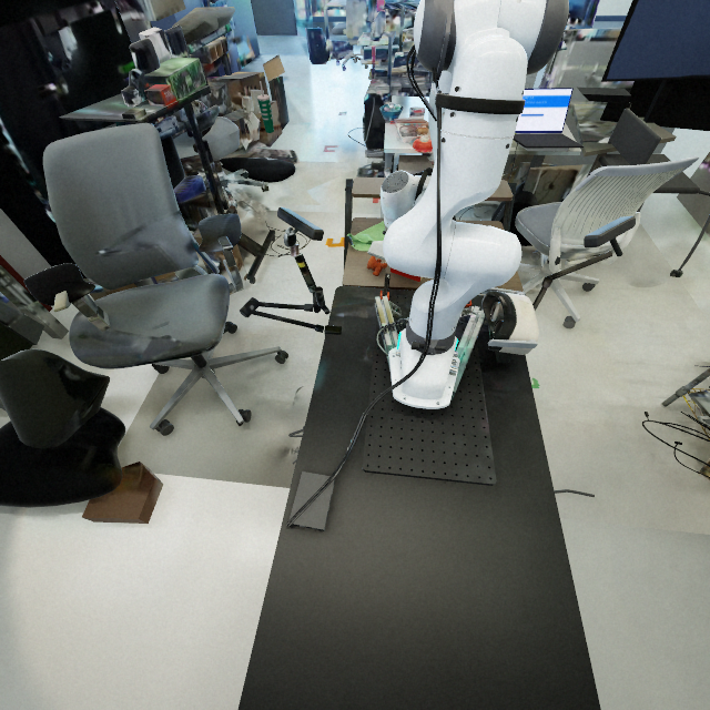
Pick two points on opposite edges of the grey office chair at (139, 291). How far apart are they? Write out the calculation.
Actual size ≈ 77.9 cm
Edge pixels: (73, 353), (222, 214)
Size in the image = sqrt((222 - 73)^2 + (353 - 214)^2) = 204 px
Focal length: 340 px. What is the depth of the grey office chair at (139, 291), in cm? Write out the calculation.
Distance from the camera = focal length * actual size / size in the image = 340 * 77.9 / 204 = 129.8 cm
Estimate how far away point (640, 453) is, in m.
1.542
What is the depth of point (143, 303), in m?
1.416
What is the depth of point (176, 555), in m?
1.343
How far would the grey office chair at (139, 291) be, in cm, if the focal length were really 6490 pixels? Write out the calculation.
Distance from the camera = focal length * actual size / size in the image = 6490 * 77.9 / 204 = 2478.3 cm
